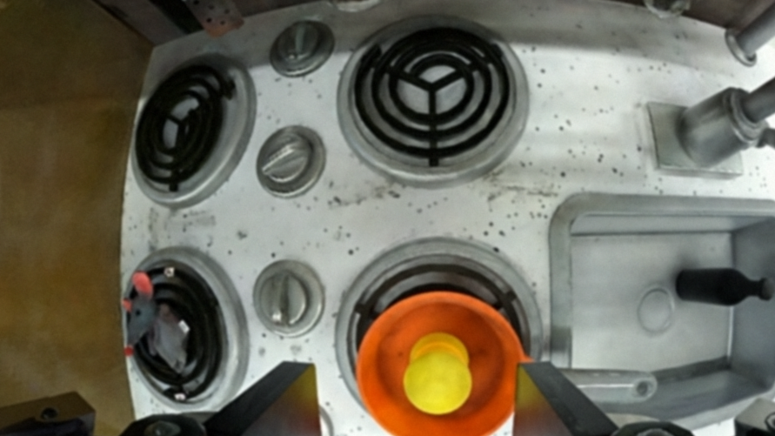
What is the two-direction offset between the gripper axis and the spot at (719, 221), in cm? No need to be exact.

25 cm to the right, 6 cm up

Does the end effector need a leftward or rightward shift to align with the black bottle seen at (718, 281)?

right

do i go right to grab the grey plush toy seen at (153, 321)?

nope

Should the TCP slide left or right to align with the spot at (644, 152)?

right

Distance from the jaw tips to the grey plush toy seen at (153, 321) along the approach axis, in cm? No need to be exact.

13 cm

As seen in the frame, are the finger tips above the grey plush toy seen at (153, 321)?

nope

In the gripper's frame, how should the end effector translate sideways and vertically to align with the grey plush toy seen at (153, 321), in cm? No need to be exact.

19 cm to the left, 2 cm down

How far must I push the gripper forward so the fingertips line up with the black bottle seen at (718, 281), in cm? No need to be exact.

14 cm

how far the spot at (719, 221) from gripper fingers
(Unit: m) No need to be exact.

0.30 m

